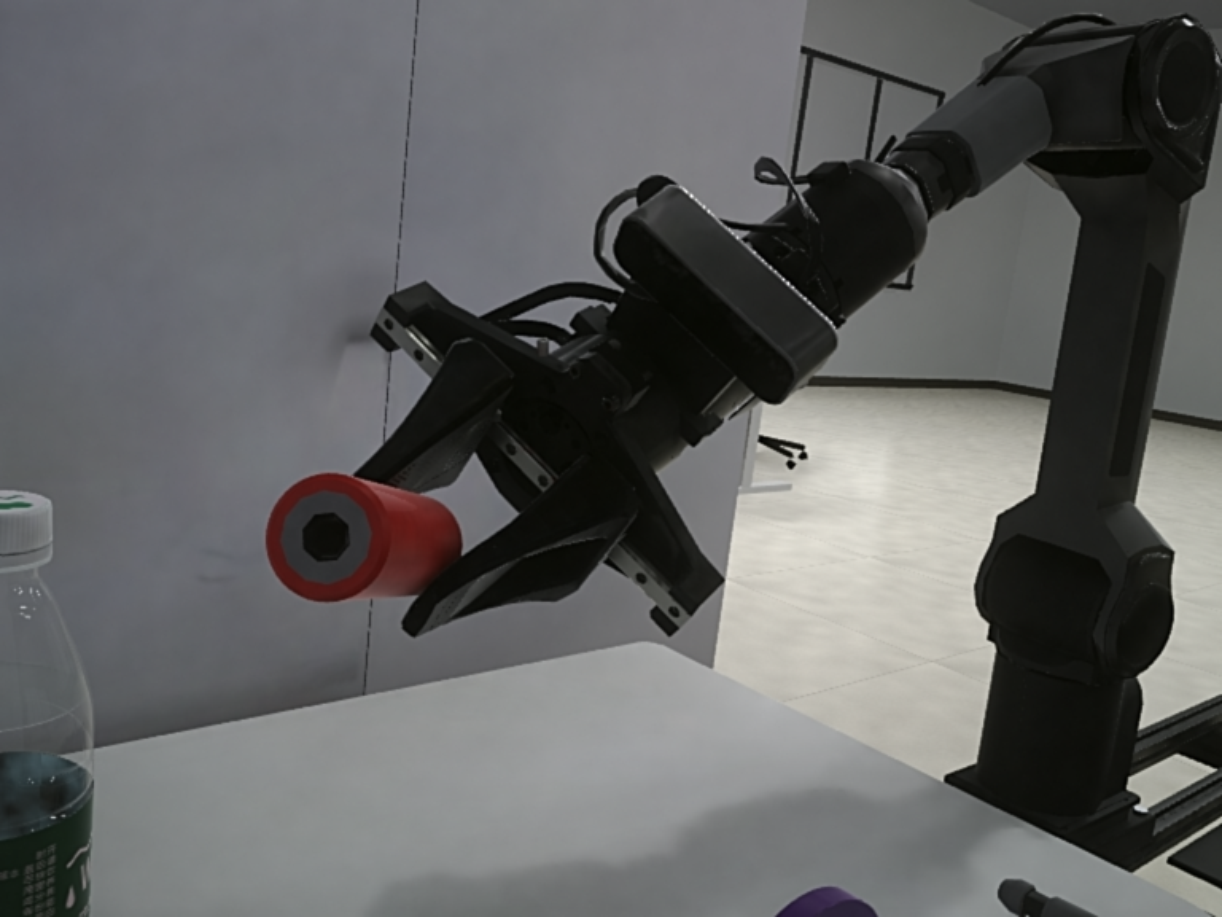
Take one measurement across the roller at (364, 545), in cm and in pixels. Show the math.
Physical size: about 2.9 cm
Edges: (364, 479), (364, 600)
Size in pixels = 600 - 479 = 121 px
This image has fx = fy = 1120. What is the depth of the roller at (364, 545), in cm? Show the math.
Depth = focal length * physical size / size in pixels = 1120 * 2.9 / 121 = 26.8 cm
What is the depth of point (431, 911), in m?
0.46
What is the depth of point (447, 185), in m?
0.70
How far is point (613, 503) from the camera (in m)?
0.34
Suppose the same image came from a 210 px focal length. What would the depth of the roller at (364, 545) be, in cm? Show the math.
Depth = focal length * physical size / size in pixels = 210 * 2.9 / 121 = 5.0 cm
